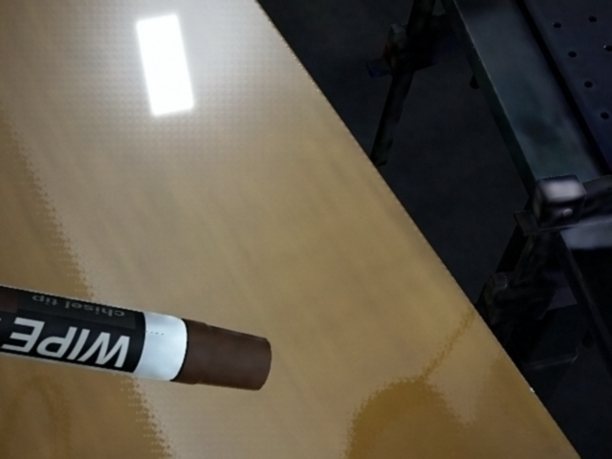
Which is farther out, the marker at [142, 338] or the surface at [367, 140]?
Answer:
surface at [367, 140]
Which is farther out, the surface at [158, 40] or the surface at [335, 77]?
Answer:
surface at [335, 77]
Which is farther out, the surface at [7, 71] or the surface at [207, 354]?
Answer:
surface at [7, 71]
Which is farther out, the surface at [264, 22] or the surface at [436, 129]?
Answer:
surface at [436, 129]
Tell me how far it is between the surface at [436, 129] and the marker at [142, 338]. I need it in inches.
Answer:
53.9
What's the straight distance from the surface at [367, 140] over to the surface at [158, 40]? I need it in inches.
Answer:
40.3
